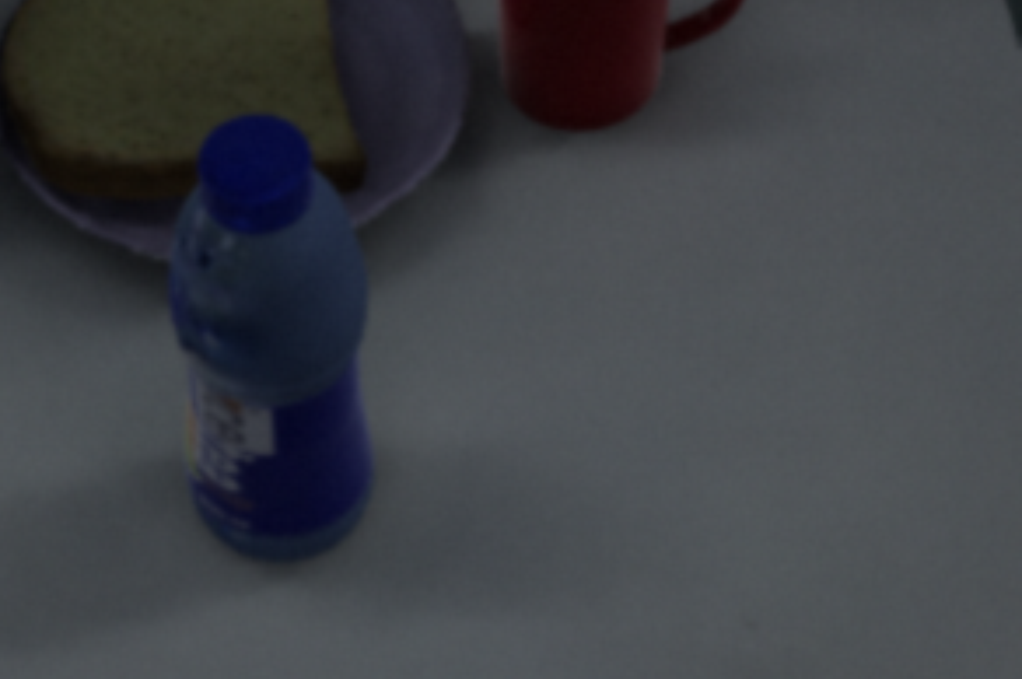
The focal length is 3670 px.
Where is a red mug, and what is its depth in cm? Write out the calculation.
Pixel: (565, 57)
Edge pixels: (497, 17), (734, 17)
Span in the image = 734 − 497 = 237 px
Physical span ≈ 10.0 cm
Distance = focal length × physical span ÷ span in the image = 3670 × 10.0 ÷ 237 = 154.9 cm
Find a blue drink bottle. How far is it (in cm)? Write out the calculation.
Pixel: (299, 327)
Edge pixels: (189, 377), (360, 360)
Span in the image = √((360 − 189)² + (377 − 360)²) = 172 px
Physical span ≈ 6.3 cm
Distance = focal length × physical span ÷ span in the image = 3670 × 6.3 ÷ 172 = 134.4 cm
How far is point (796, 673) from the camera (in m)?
1.38
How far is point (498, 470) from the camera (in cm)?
144.0
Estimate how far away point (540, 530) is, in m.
1.42
